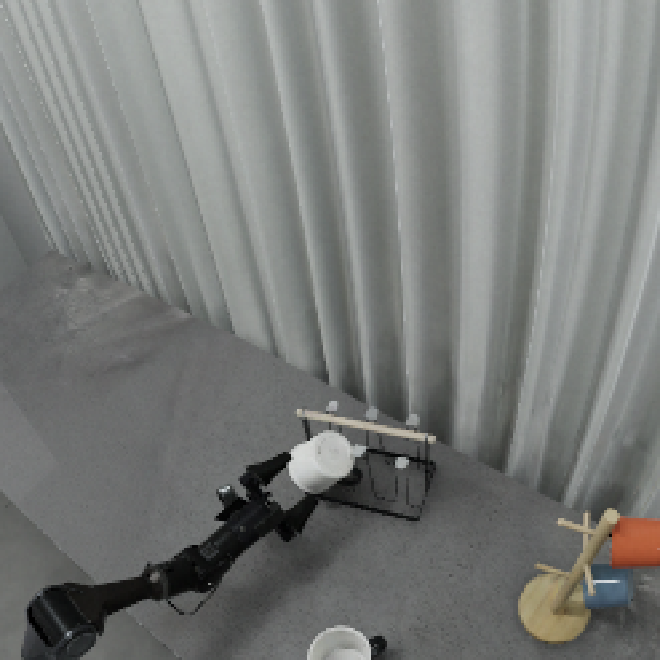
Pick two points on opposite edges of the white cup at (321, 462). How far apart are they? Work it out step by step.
Real span: about 8.7 cm
Edges: (311, 438), (330, 485)
Apparent span = sqrt((330 - 311)^2 + (485 - 438)^2) = 51 px
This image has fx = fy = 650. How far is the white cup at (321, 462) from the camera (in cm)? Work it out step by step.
Distance from the camera = focal length * real span / apparent span = 650 * 8.7 / 51 = 110.9 cm
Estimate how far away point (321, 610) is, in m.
1.079
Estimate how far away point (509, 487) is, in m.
1.156
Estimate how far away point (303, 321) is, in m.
1.378
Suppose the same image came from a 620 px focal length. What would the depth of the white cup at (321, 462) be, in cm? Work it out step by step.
Distance from the camera = focal length * real span / apparent span = 620 * 8.7 / 51 = 105.8 cm
